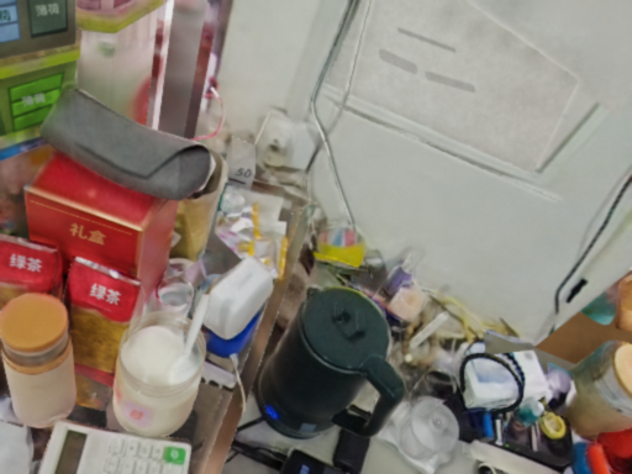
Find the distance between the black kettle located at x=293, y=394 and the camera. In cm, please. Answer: 84.3
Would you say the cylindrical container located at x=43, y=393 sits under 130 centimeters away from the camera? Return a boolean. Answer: true
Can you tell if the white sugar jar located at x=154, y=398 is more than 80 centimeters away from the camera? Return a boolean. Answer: false
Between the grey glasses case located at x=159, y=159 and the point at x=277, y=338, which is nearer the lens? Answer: grey glasses case located at x=159, y=159
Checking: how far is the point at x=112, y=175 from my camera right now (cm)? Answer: 56.4
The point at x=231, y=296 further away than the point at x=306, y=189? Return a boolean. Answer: false
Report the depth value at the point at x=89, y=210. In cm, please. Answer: 54.8
